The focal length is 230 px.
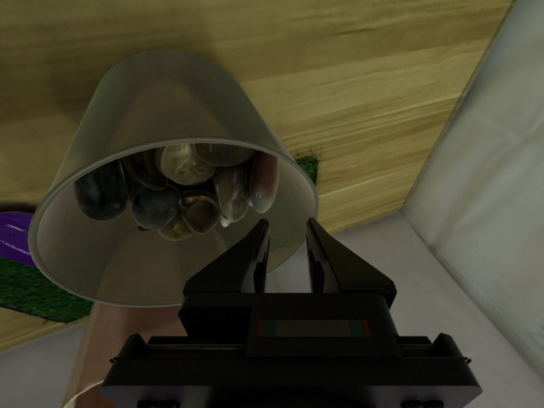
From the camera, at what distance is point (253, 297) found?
0.078 meters

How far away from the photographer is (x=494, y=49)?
28.6cm

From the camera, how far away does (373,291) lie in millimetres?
78

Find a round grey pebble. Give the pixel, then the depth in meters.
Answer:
(163, 202), 0.186 meters

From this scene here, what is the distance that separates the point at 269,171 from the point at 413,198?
0.465 metres

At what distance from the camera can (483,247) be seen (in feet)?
1.250

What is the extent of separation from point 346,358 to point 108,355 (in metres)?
0.246

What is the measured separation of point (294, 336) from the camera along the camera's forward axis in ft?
0.216

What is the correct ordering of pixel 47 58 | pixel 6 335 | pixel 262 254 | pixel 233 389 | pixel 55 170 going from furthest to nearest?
pixel 6 335
pixel 55 170
pixel 47 58
pixel 262 254
pixel 233 389

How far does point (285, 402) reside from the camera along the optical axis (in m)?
0.059

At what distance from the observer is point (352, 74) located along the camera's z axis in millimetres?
267

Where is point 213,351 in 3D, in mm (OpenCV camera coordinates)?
(-17, 46, 72)

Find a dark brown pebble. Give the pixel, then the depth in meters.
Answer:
[207, 214], 0.202 meters

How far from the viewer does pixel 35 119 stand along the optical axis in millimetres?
215

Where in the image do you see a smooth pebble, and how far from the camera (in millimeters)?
[266, 180], 187 millimeters

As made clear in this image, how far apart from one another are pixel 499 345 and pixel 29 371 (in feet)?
2.642

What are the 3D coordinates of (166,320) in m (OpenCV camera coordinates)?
(-0.100, 0.114, 0.231)

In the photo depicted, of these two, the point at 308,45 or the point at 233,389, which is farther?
the point at 308,45

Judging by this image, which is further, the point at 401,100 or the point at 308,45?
the point at 401,100

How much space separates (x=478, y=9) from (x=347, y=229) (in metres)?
0.425
